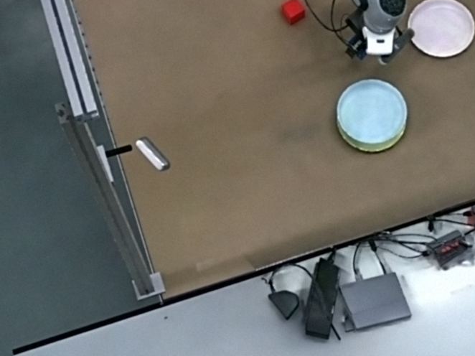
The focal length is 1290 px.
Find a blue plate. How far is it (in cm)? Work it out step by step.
Pixel: (364, 107)
Edge pixels: (337, 111), (406, 111)
Span in pixels = 406 − 337 = 69 px
Physical span ≈ 18.7 cm
Depth = focal length × physical span / span in pixels = 1290 × 18.7 / 69 = 349.6 cm
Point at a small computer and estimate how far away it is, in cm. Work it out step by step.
Pixel: (364, 307)
Edge pixels: (346, 308), (403, 294)
Span in pixels = √((403 − 346)² + (308 − 294)²) = 59 px
Physical span ≈ 15.2 cm
Depth = focal length × physical span / span in pixels = 1290 × 15.2 / 59 = 332.3 cm
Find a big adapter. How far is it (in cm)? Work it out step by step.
Pixel: (327, 273)
Edge pixels: (316, 337), (331, 262)
Span in pixels = √((331 − 316)² + (337 − 262)²) = 76 px
Physical span ≈ 19.7 cm
Depth = focal length × physical span / span in pixels = 1290 × 19.7 / 76 = 334.4 cm
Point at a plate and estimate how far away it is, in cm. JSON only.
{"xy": [445, 19], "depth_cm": 365.8}
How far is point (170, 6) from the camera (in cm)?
372.3
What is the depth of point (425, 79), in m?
3.590
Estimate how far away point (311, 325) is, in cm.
329.8
